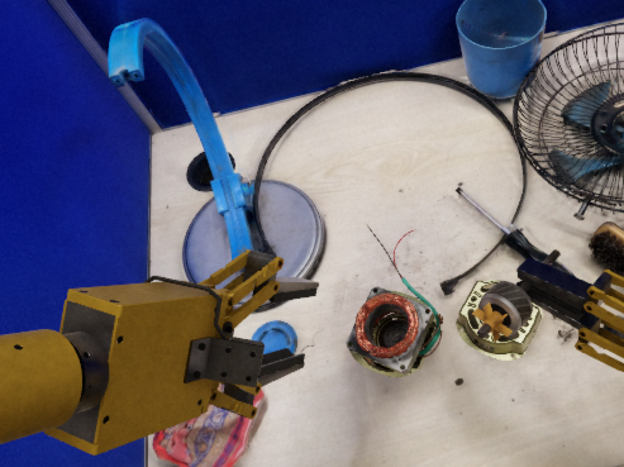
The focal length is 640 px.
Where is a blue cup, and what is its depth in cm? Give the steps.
Location: (491, 68)
Edge pixels: (462, 49), (544, 33)
Apparent span = sqrt((544 - 462)**2 + (49 - 33)**2) = 84 px
Actual span ~ 10.7 cm
Depth = focal length * actual span / apparent span = 640 * 10.7 / 84 = 81.5 cm
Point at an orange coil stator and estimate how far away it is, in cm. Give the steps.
Location: (410, 343)
Edge pixels: (376, 363), (403, 296)
Apparent span = sqrt((403 - 376)**2 + (363 - 296)**2) = 72 px
Actual span ~ 7.7 cm
Depth = focal length * actual span / apparent span = 640 * 7.7 / 72 = 68.4 cm
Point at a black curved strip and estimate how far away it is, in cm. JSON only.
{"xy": [342, 87], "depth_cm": 96.7}
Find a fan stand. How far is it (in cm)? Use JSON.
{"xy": [233, 217], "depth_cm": 82.7}
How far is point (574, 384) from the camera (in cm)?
71.4
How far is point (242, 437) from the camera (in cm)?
73.2
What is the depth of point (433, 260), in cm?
81.5
